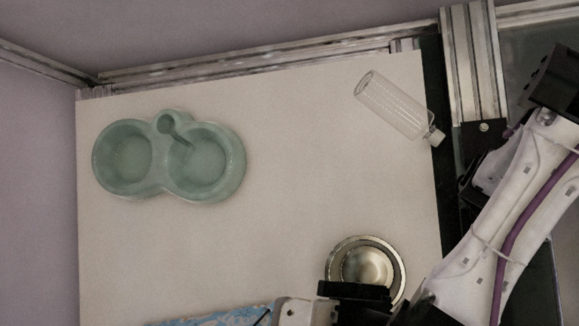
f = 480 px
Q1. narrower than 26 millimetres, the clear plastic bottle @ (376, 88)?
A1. No.

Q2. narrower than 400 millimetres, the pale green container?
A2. Yes.

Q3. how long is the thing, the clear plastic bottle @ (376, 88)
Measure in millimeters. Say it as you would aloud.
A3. One hundred forty-eight millimetres.

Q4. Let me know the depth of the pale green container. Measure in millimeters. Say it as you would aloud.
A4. Nine hundred fifty-one millimetres.

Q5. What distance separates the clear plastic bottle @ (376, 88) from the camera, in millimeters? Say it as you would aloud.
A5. Seven hundred ninety-six millimetres.

